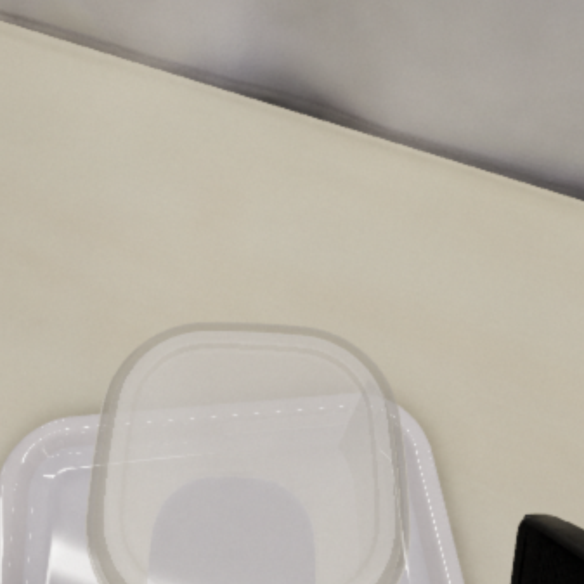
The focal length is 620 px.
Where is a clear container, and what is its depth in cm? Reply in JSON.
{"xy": [203, 477], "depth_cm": 11.6}
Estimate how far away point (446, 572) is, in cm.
25.8
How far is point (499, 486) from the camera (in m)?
0.288
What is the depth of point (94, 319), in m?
0.320
